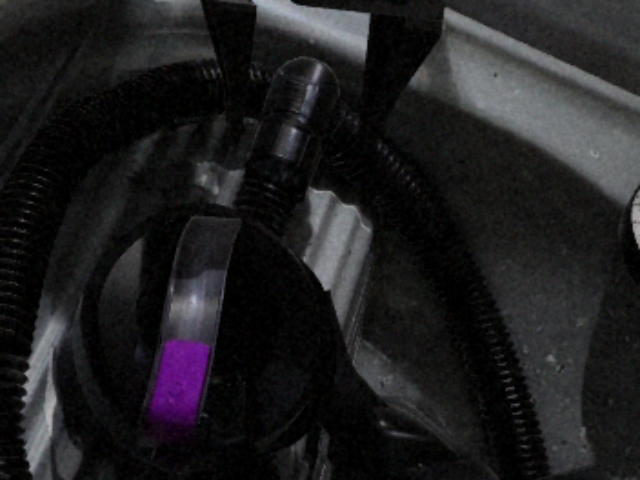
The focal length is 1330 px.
depth at the black vacuum cleaner component at (193,339) (cm): 64.8
depth at the surface at (424,66) (cm): 93.7
depth at the black ribbed vacuum hose at (24,195) (cm): 71.9
depth at the surface at (546,248) (cm): 96.8
